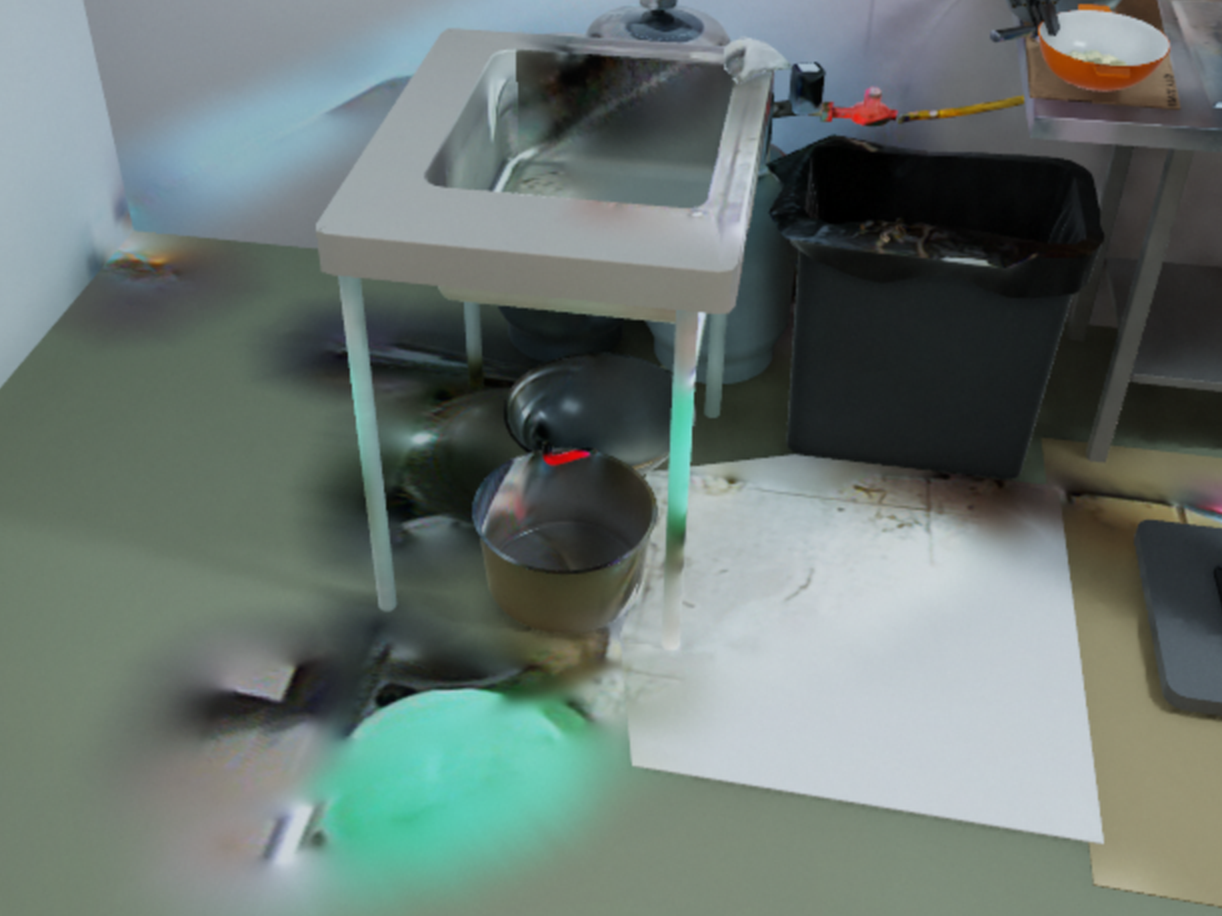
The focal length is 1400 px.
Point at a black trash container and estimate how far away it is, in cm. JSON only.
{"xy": [1051, 223], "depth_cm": 264.3}
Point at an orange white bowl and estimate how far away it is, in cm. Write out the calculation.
Position in the image: (1127, 43)
Opposite edges: (1041, 24), (1151, 72)
Apparent size = √((1151 - 1041)² + (72 - 24)²) = 120 px
Actual size ≈ 19.5 cm
Depth = focal length × actual size / apparent size = 1400 × 19.5 / 120 = 227.5 cm
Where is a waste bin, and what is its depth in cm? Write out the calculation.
Position in the image: (853, 395)
Opposite edges: (792, 351), (1043, 392)
Apparent size = √((1043 - 792)² + (392 - 351)²) = 254 px
Actual size ≈ 46.1 cm
Depth = focal length × actual size / apparent size = 1400 × 46.1 / 254 = 254.1 cm
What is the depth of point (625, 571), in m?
2.374
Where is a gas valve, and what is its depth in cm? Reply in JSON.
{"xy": [811, 87], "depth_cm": 266.4}
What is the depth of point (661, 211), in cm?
204.8
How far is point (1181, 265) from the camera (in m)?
2.939
